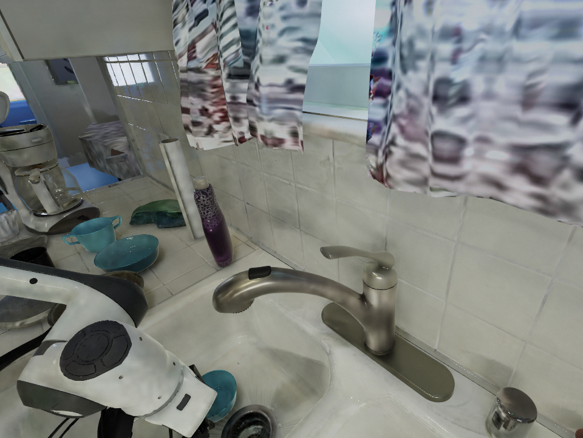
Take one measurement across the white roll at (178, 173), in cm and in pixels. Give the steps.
Physical size: about 28.2 cm
Edge pixels: (167, 138), (200, 237)
Apparent size = sqrt((200 - 167)^2 + (237 - 138)^2) = 104 px
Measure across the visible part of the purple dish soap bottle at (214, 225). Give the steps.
Physical size: about 23.0 cm
Edge pixels: (199, 176), (227, 266)
Apparent size = sqrt((227 - 199)^2 + (266 - 176)^2) = 94 px
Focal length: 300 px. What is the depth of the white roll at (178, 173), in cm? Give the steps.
Depth = focal length * physical size / apparent size = 300 * 28.2 / 104 = 81.3 cm
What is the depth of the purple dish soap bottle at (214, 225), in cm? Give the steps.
Depth = focal length * physical size / apparent size = 300 * 23.0 / 94 = 73.4 cm
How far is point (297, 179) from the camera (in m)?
0.603
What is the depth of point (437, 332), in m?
0.503
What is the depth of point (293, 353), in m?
0.666
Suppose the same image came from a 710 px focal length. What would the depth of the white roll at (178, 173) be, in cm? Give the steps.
Depth = focal length * physical size / apparent size = 710 * 28.2 / 104 = 192.5 cm
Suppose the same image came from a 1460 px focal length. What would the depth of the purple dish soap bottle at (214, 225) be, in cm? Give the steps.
Depth = focal length * physical size / apparent size = 1460 * 23.0 / 94 = 357.2 cm
